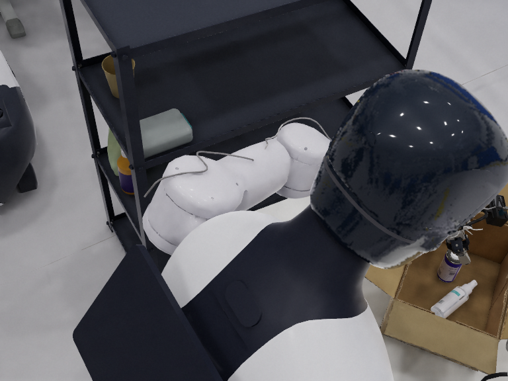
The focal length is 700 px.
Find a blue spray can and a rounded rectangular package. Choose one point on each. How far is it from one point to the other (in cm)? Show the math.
Blue spray can: at (442, 274), depth ≈ 166.0 cm
Rounded rectangular package: at (165, 133), depth ≈ 163.3 cm
Gap in the image plane ≈ 73.4 cm
Depth gap = 166.0 - 163.3 = 2.7 cm
Distance = √(gap in the image plane² + depth gap²) = √(73.4² + 2.7²) = 73.4 cm
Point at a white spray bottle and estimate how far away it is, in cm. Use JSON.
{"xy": [451, 305], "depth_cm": 160.3}
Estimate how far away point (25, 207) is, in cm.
234.0
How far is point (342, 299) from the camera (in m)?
0.78
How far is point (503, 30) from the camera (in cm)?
328.1
